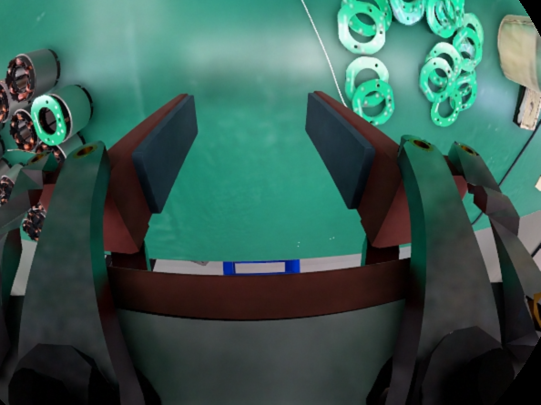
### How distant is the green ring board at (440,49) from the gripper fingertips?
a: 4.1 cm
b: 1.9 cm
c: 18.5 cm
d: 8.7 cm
c: 18.5 cm

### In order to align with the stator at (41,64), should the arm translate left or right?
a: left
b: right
a: left

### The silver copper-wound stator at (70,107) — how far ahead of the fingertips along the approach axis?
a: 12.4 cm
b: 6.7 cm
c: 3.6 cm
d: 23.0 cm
c: 3.6 cm

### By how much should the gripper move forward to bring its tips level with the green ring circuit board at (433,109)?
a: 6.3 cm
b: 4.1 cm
a: 6.3 cm

